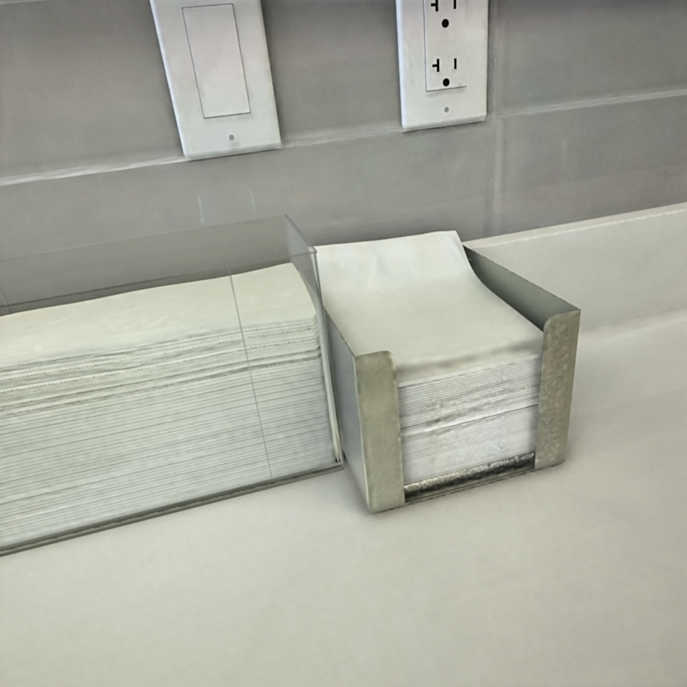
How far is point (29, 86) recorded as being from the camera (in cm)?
34.8

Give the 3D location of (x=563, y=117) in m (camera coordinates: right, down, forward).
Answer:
(0.185, -0.191, 0.449)

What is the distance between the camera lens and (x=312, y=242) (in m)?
0.438

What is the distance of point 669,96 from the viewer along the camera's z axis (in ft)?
1.530

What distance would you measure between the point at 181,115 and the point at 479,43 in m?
0.228

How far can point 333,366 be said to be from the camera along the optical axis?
352mm

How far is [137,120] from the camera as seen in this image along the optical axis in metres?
0.371

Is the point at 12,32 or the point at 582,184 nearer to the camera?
the point at 12,32

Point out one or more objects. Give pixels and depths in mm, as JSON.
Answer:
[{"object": "grey napkin holder", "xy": [376, 372], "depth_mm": 287}, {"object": "clear napkin holder", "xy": [238, 351], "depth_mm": 315}]

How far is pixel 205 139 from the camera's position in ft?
1.252

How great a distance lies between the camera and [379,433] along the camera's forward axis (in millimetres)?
305

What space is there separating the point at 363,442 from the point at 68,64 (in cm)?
30.9

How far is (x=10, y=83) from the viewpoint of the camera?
1.130ft

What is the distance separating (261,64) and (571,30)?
24.8cm

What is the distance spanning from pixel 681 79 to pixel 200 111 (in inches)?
16.12

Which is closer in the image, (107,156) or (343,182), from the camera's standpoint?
(107,156)

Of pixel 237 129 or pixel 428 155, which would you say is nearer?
pixel 237 129

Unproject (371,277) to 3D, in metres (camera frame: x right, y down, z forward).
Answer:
(0.021, -0.050, 0.401)
